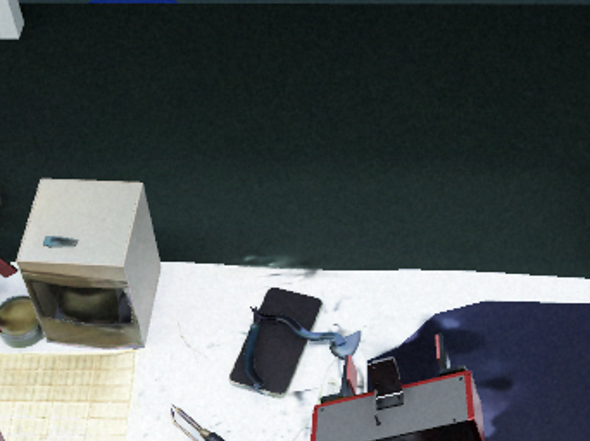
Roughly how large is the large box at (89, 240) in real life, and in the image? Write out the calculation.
Real size ≈ 22.3 cm
Edge pixels: (85, 347), (92, 181)
Apparent size = √((92 − 85)² + (347 − 181)²) = 166 px
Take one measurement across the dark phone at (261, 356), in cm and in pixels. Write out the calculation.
Real size ≈ 8.2 cm
Edge pixels: (240, 348), (296, 371)
Apparent size = √((296 − 240)² + (371 − 348)²) = 61 px
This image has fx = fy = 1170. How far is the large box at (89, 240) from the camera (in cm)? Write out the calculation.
Distance from the camera = focal length × real size ÷ apparent size = 1170 × 22.3 ÷ 166 = 157.2 cm
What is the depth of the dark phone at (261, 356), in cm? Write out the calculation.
Distance from the camera = focal length × real size ÷ apparent size = 1170 × 8.2 ÷ 61 = 157.3 cm
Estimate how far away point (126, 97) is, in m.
1.831
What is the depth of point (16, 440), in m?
1.478
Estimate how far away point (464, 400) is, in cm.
109.7
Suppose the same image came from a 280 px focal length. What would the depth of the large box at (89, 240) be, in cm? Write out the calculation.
Distance from the camera = focal length × real size ÷ apparent size = 280 × 22.3 ÷ 166 = 37.6 cm
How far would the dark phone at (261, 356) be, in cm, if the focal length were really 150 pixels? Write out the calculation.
Distance from the camera = focal length × real size ÷ apparent size = 150 × 8.2 ÷ 61 = 20.2 cm
